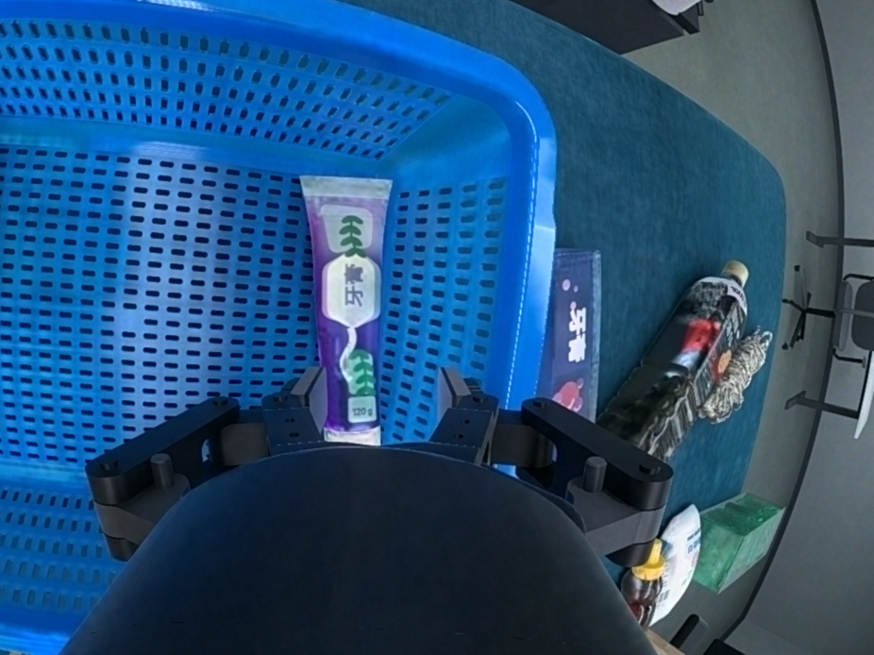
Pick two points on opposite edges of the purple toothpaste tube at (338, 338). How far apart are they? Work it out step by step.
True span ≈ 13.6 cm
Edges: (335, 430), (345, 177)
Span in pixels = √((345 − 335)² + (430 − 177)²) = 253 px
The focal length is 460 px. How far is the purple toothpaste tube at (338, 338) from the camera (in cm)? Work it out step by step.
Distance from the camera = focal length × true span / span in pixels = 460 × 13.6 / 253 = 24.7 cm
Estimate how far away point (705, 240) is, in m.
0.435
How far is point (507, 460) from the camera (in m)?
0.132
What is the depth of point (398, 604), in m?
0.027
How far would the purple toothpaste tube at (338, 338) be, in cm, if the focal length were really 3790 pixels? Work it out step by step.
Distance from the camera = focal length × true span / span in pixels = 3790 × 13.6 / 253 = 203.7 cm
